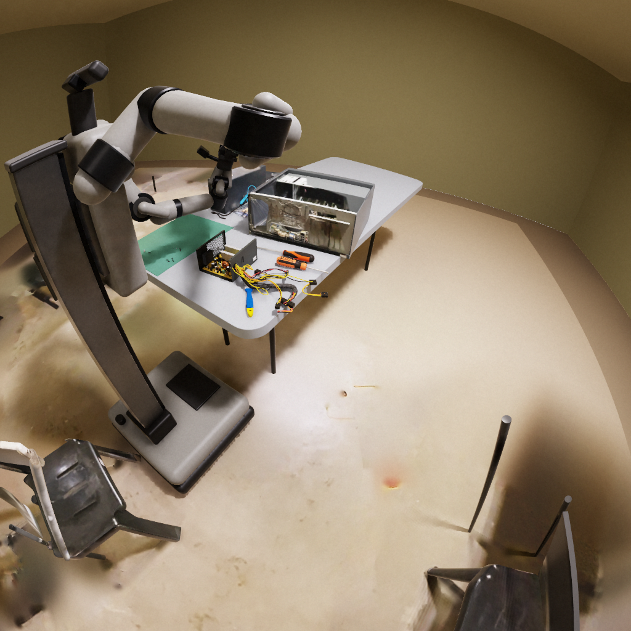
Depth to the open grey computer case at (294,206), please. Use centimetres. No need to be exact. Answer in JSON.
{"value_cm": 103}
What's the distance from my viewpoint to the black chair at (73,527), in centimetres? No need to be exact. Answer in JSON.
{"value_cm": 56}
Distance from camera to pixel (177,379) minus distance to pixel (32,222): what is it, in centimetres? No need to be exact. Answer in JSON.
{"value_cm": 82}
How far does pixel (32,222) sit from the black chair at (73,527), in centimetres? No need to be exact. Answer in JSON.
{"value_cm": 84}
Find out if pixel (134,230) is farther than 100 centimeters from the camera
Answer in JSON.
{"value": false}
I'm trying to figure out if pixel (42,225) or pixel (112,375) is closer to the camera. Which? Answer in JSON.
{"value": "pixel (42,225)"}
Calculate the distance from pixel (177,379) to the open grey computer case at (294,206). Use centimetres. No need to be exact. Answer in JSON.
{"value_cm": 86}
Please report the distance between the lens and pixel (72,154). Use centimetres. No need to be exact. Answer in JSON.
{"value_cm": 44}
